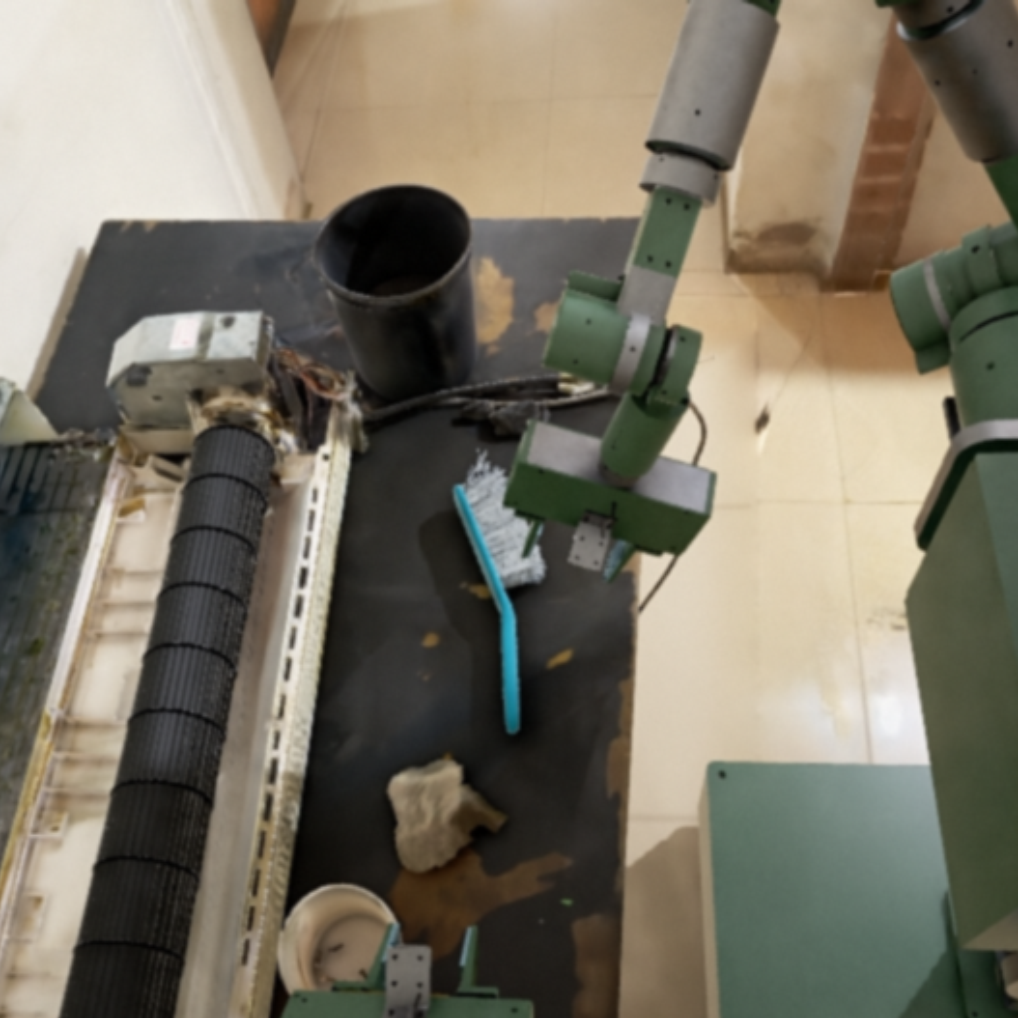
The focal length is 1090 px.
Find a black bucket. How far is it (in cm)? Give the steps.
Position in the image: (367, 257)
Endpoints: (378, 187), (430, 393)
Size in pixels = √((430 - 378)² + (393 - 187)²) = 212 px
Real size ≈ 24.2 cm
Depth = focal length · real size / size in pixels = 1090 · 24.2 / 212 = 124.4 cm
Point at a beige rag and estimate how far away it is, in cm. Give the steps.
Position in the image: (422, 818)
Endpoints: (409, 768), (459, 847)
Size in pixels = √((459 - 409)² + (847 - 768)²) = 93 px
Real size ≈ 9.5 cm
Depth = focal length · real size / size in pixels = 1090 · 9.5 / 93 = 111.3 cm
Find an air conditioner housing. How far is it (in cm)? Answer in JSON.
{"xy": [72, 850], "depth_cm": 108.5}
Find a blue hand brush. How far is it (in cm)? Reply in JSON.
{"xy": [501, 532], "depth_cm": 117.8}
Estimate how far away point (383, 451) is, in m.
1.300
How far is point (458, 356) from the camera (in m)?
1.286
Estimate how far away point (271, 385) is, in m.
1.195
